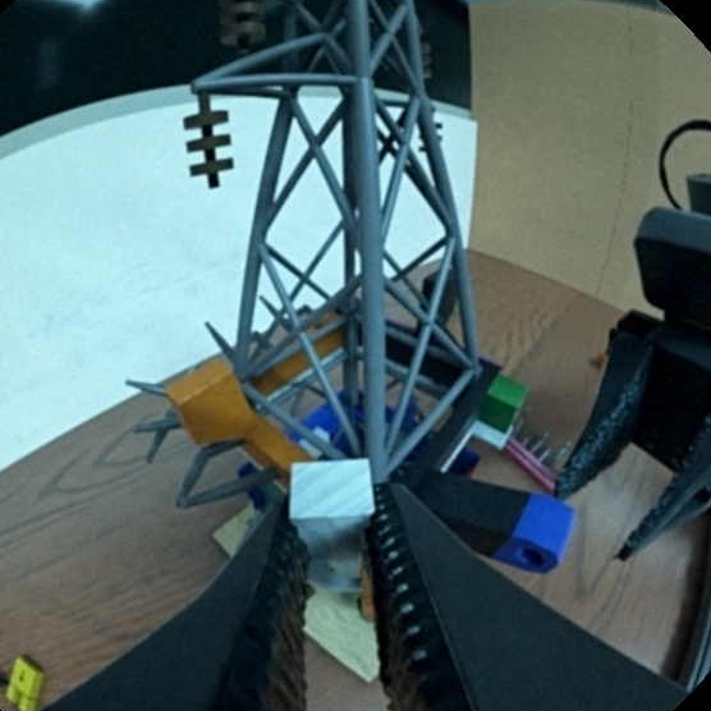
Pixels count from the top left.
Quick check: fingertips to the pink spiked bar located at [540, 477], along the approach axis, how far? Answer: 17.1 centimeters
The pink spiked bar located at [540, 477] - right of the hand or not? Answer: yep
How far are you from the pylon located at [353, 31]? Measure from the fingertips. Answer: 12.2 centimeters
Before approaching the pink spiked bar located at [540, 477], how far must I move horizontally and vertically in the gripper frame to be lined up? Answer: right by 22.5 centimeters and down by 17.0 centimeters
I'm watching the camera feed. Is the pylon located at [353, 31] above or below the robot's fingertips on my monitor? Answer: above
